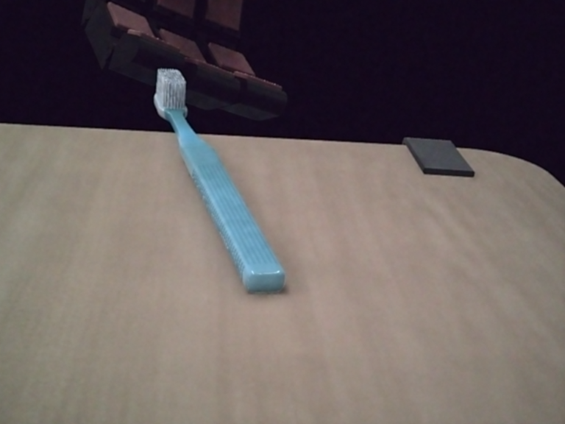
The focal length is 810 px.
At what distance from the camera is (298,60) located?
1.10 metres

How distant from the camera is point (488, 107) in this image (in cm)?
125.3

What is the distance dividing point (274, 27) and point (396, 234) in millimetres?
849

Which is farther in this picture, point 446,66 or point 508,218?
point 446,66

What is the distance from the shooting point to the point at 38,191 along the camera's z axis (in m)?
0.27

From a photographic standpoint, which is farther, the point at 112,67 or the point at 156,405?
the point at 112,67

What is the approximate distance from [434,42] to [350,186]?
906mm

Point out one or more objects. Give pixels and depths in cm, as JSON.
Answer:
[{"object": "light blue toothbrush", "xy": [232, 220], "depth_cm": 24.5}]

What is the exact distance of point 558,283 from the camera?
9.42 inches

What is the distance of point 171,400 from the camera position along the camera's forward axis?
6.81 inches

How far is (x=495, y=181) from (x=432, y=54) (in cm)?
88.0

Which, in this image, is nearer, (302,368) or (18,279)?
(302,368)

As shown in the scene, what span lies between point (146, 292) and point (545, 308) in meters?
0.11

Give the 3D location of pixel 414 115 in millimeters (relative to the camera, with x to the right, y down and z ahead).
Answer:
(197, -144, 1201)

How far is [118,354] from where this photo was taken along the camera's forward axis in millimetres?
187

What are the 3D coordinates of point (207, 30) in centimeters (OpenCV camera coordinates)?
(-4.7, -11.4, 50.7)

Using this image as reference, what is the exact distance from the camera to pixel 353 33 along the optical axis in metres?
1.14

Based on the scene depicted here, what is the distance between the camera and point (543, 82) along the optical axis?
123.8cm
